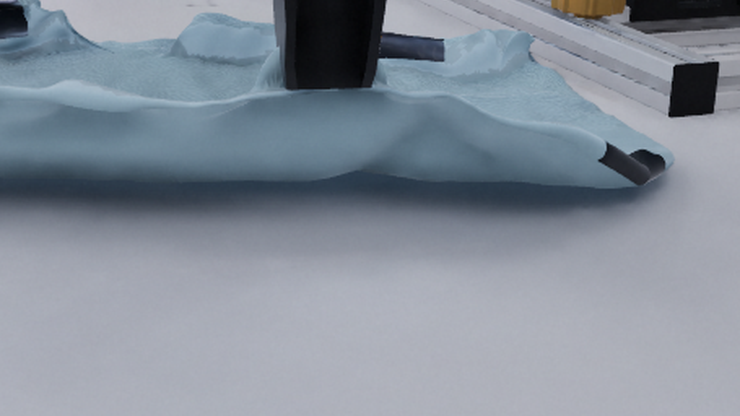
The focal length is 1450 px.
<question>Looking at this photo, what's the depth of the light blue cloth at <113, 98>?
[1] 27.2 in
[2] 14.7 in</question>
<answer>[2] 14.7 in</answer>
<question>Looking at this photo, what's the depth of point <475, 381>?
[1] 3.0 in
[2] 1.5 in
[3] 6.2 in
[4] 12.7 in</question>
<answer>[4] 12.7 in</answer>
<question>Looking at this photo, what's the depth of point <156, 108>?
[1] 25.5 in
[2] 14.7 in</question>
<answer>[2] 14.7 in</answer>
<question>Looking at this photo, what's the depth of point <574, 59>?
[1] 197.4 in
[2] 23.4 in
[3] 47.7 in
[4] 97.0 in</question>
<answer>[2] 23.4 in</answer>
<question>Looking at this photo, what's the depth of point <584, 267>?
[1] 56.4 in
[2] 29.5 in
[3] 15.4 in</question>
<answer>[3] 15.4 in</answer>
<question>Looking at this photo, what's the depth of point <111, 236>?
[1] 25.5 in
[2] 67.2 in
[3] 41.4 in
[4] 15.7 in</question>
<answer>[4] 15.7 in</answer>
